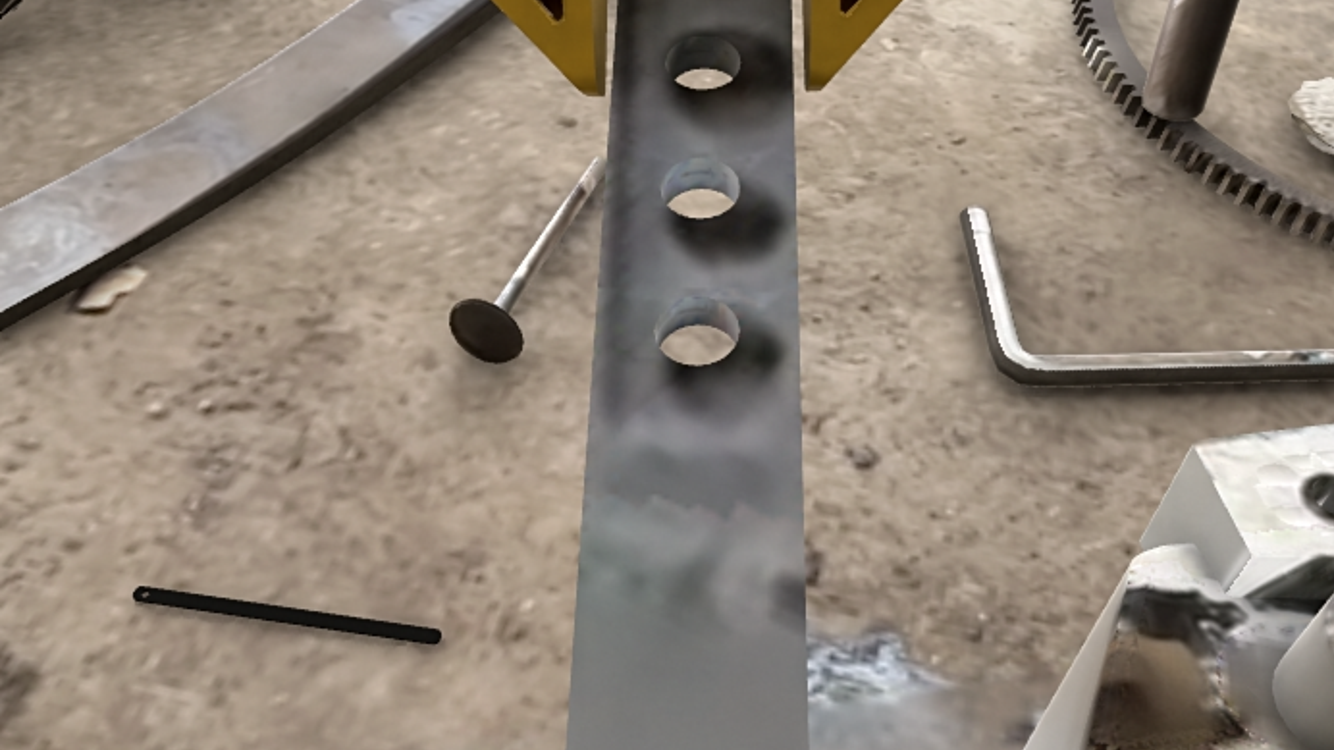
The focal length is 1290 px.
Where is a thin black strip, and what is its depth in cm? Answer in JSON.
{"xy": [259, 612], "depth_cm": 50.3}
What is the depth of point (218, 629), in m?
0.500
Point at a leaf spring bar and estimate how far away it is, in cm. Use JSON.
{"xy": [51, 255], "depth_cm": 59.9}
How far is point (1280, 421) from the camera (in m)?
0.605
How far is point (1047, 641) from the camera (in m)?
0.523
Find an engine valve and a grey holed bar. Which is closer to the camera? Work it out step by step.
Engine valve: at (469, 328), depth ≈ 58.0 cm
Grey holed bar: at (656, 685), depth ≈ 13.0 cm
Depths: 13.0 < 58.0
Closer: grey holed bar
